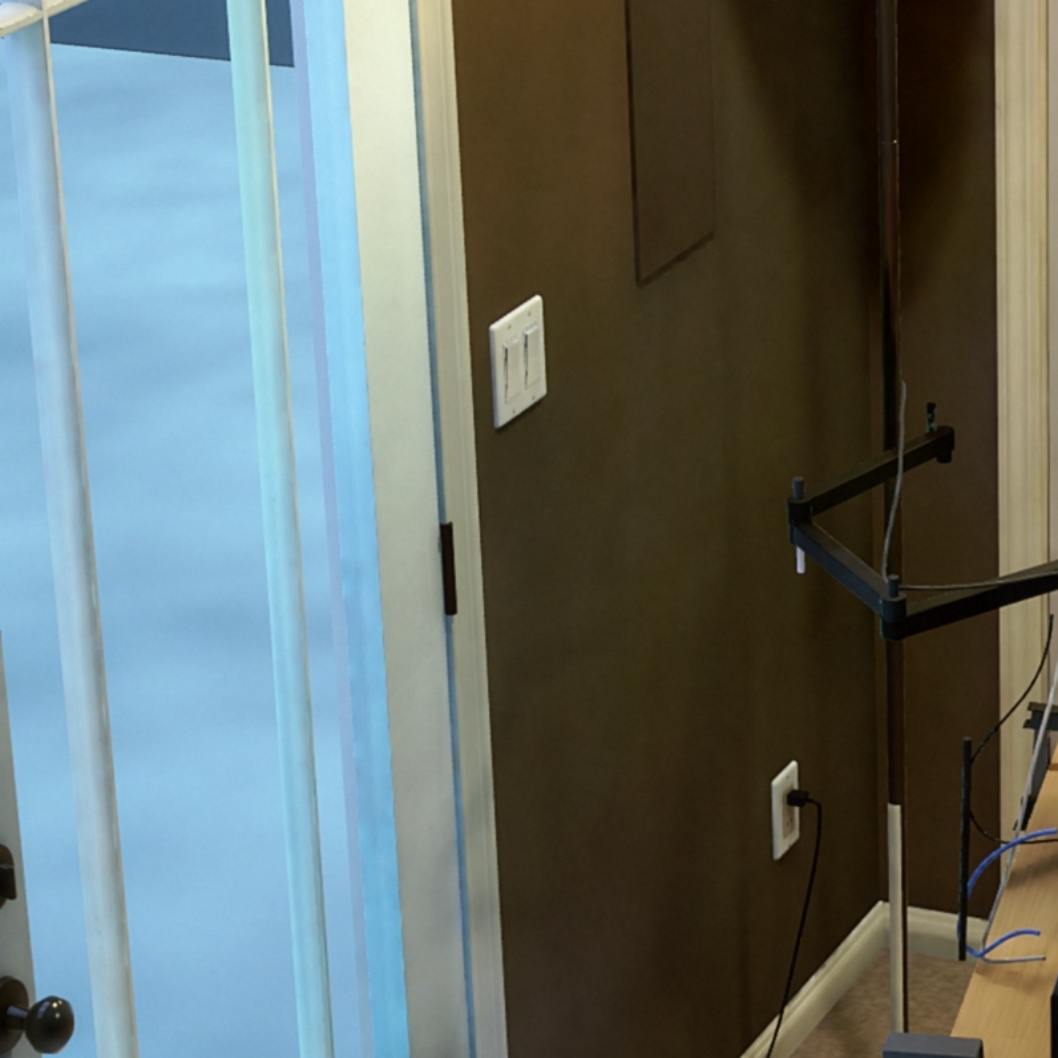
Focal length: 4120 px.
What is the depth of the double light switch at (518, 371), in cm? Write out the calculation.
Actual span ~ 11.5 cm
Endpoints: (515, 310), (520, 413)
Apparent span = sqrt((520 - 515)**2 + (413 - 310)**2) = 103 px
Distance from the camera = focal length * actual span / apparent span = 4120 * 11.5 / 103 = 460.0 cm
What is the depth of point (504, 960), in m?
4.55
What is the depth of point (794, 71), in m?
5.02
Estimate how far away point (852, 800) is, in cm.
549.1
